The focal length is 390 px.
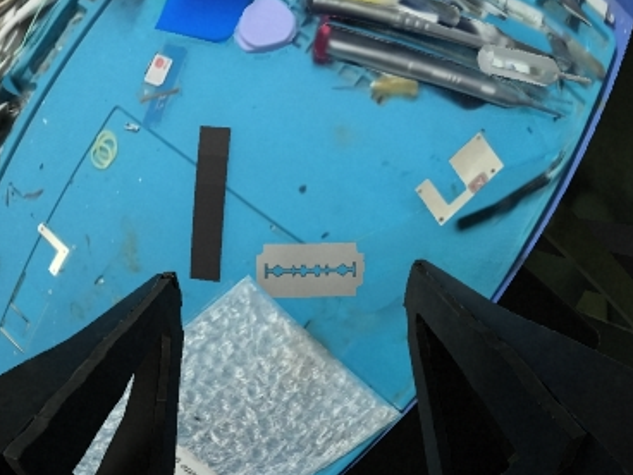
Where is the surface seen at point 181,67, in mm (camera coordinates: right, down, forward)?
(-53, -66, 136)

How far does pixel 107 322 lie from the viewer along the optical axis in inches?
2.58

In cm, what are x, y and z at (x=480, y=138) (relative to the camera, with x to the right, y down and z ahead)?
(6.8, -3.9, 14.6)

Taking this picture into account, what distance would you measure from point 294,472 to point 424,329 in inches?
4.68

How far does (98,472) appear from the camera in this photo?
0.068 metres

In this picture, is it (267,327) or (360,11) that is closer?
(360,11)

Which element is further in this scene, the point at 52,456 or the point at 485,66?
the point at 485,66

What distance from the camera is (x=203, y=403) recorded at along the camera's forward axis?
152 mm

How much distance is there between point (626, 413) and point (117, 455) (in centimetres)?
9.3

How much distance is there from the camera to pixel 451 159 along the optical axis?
146mm

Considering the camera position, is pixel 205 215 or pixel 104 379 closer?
pixel 104 379

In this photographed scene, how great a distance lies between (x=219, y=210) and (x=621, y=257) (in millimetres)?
582

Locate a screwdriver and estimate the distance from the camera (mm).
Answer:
(375, 50), 129 mm

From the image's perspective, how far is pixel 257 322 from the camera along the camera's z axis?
5.80 inches

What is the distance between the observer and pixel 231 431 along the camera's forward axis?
0.510 ft

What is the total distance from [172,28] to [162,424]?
0.136m

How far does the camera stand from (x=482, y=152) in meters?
0.147

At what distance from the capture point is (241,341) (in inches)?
5.83

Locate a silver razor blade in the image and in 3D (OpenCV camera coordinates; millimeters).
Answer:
(308,283), at (-3, 18, 151)
